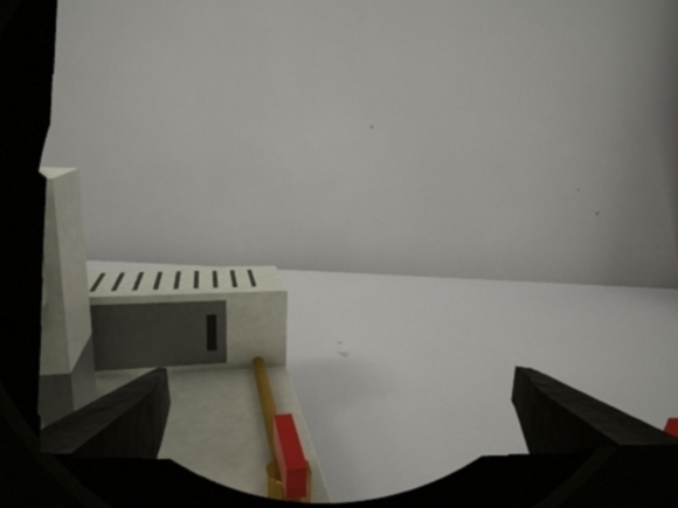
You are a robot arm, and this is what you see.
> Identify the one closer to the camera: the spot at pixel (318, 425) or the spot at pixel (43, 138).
the spot at pixel (43, 138)
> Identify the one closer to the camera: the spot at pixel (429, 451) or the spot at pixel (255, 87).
the spot at pixel (429, 451)
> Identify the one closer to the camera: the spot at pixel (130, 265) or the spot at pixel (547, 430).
the spot at pixel (547, 430)
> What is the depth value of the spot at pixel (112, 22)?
The spot at pixel (112, 22) sits about 66.7 cm away.
